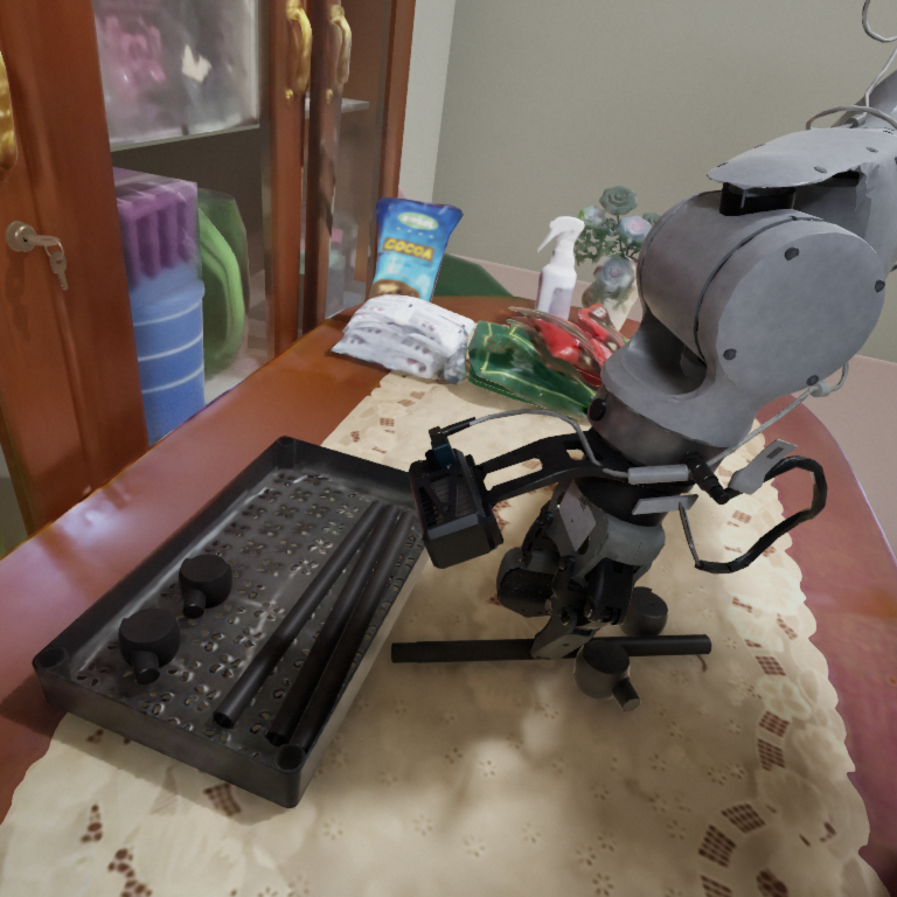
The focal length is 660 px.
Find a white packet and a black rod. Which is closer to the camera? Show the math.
White packet: pixel (440, 346), depth ≈ 77.3 cm
Black rod: pixel (421, 652), depth ≈ 43.1 cm
Comparison: 43.1 < 77.3
Answer: black rod
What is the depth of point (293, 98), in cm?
75.3
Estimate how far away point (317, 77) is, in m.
0.778
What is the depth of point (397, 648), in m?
0.431
